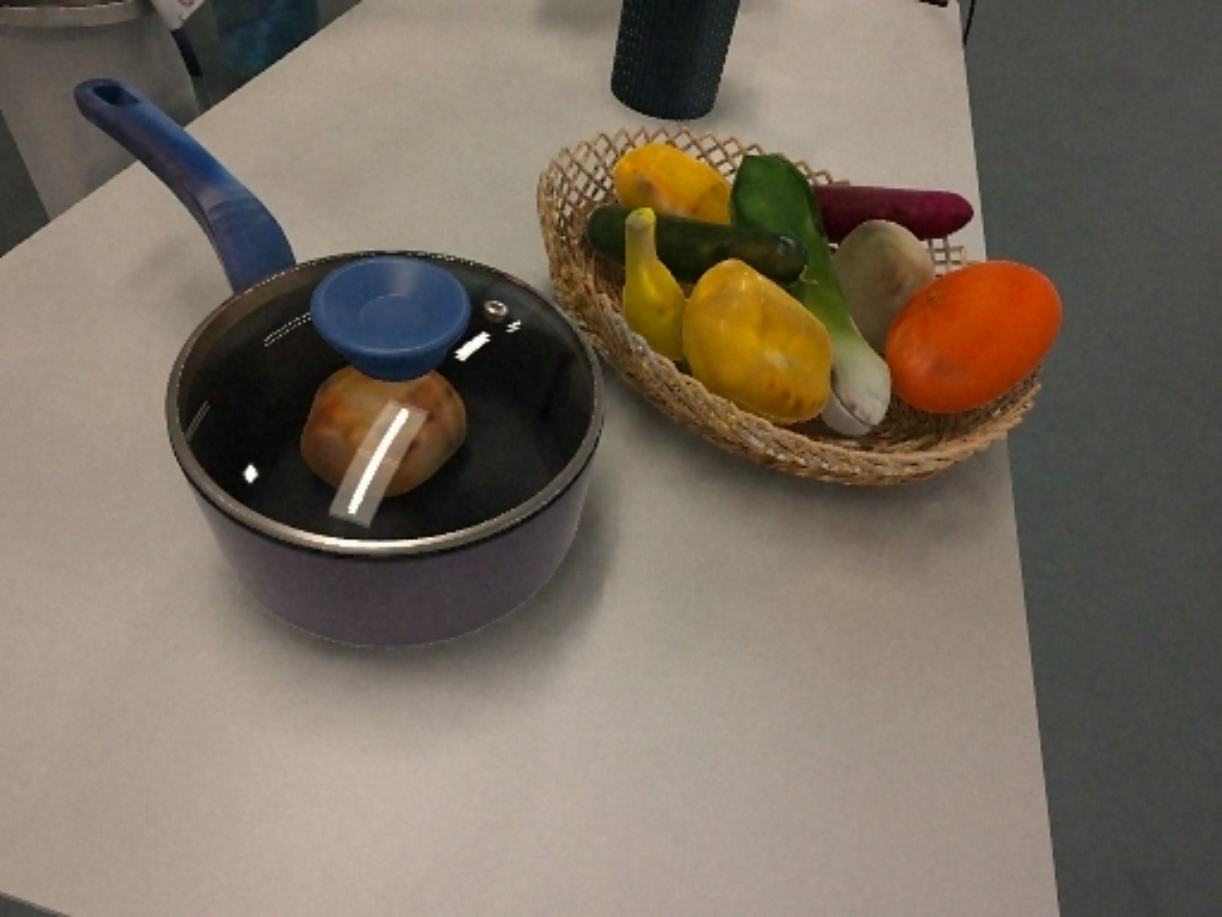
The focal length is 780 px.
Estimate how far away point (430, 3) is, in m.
0.763
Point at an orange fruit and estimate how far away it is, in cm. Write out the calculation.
Position in the image: (979, 359)
Opposite edges: (935, 281), (1009, 391)
Span in the image = sqrt((1009 - 935)**2 + (391 - 281)**2) = 133 px
Actual span ~ 7.3 cm
Depth = focal length * actual span / span in the image = 780 * 7.3 / 133 = 42.8 cm
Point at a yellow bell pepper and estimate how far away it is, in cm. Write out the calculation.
Position in the image: (745, 359)
Opposite edges: (687, 302), (829, 393)
Span in the image = sqrt((829 - 687)**2 + (393 - 302)**2) = 169 px
Actual span ~ 8.7 cm
Depth = focal length * actual span / span in the image = 780 * 8.7 / 169 = 40.2 cm
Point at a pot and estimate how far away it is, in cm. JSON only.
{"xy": [414, 600], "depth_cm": 29.4}
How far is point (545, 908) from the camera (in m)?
0.282
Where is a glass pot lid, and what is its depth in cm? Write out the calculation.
Position in the image: (313, 411)
Opposite edges: (165, 403), (603, 403)
Span in the image = 603 - 165 = 438 px
Actual span ~ 16.8 cm
Depth = focal length * actual span / span in the image = 780 * 16.8 / 438 = 29.9 cm
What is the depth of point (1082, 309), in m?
1.967
